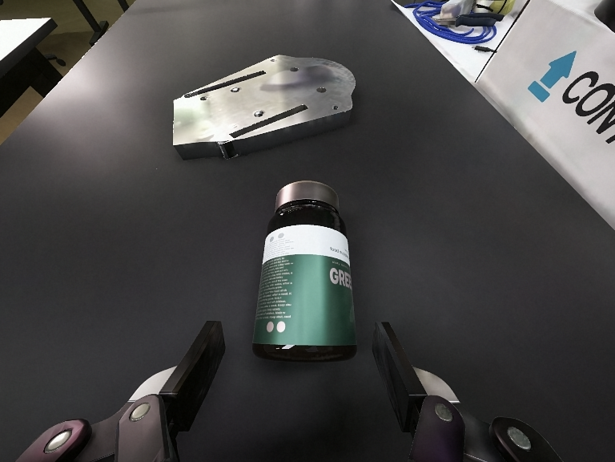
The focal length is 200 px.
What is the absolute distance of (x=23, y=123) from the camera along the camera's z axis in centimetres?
27.7

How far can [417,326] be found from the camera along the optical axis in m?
0.156

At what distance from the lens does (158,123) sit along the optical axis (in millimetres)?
279

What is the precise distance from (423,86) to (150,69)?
0.479 m

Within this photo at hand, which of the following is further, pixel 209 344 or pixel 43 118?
pixel 43 118

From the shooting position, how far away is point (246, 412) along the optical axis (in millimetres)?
131

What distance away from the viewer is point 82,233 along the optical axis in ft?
0.639

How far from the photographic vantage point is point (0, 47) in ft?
1.166

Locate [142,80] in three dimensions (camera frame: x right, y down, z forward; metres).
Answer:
(-0.282, -0.256, 0.334)

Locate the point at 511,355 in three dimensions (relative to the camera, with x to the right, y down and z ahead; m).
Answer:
(0.153, 0.094, 0.147)

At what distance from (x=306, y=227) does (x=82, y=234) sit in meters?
0.232

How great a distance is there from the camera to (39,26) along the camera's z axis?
402 mm

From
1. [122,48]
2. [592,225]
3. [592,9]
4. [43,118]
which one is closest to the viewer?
[592,225]

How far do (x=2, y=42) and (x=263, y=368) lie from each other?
73.4cm

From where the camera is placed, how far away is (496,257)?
18.4 centimetres

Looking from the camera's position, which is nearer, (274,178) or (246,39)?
(274,178)

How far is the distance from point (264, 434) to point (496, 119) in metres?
0.452
